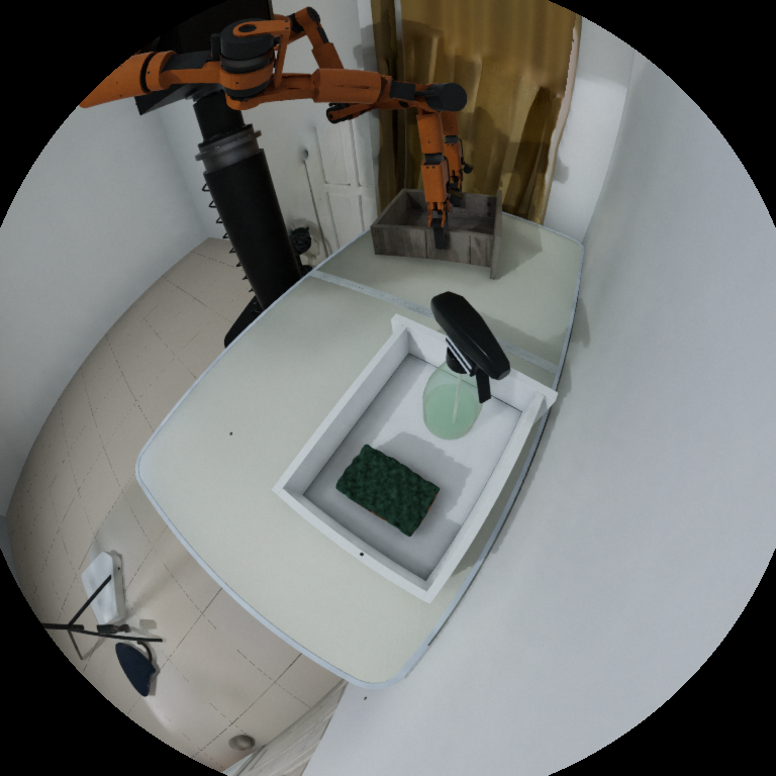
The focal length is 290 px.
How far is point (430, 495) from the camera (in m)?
0.321
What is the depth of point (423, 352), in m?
0.432
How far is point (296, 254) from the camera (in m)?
1.526
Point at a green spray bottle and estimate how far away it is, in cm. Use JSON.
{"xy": [451, 391], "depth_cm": 29.1}
